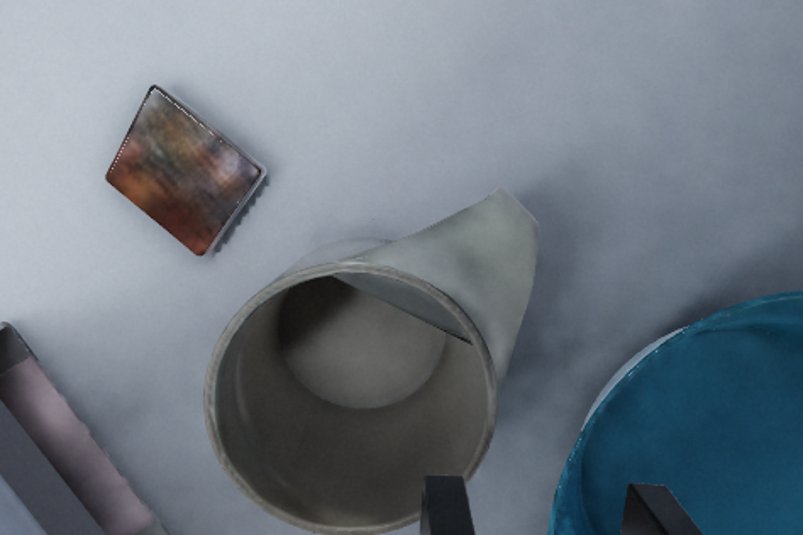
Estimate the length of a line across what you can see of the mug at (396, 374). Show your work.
Physical size ≈ 9.2 cm
Edges: (208, 436), (516, 336)
Size in pixels = √((516 − 208)² + (436 − 336)²) = 324 px
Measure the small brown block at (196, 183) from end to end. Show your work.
Physical size ≈ 4.7 cm
Edges: (128, 128), (236, 216)
Size in pixels = √((236 − 128)² + (216 − 128)²) = 139 px
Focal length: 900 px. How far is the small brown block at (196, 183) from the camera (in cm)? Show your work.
Depth = focal length × physical size ÷ size in pixels = 900 × 4.7 ÷ 139 = 30.4 cm
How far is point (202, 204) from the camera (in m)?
0.33
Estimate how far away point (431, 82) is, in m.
0.33
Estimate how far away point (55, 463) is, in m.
0.35
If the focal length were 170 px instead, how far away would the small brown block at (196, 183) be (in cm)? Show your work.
Depth = focal length × physical size ÷ size in pixels = 170 × 4.7 ÷ 139 = 5.7 cm
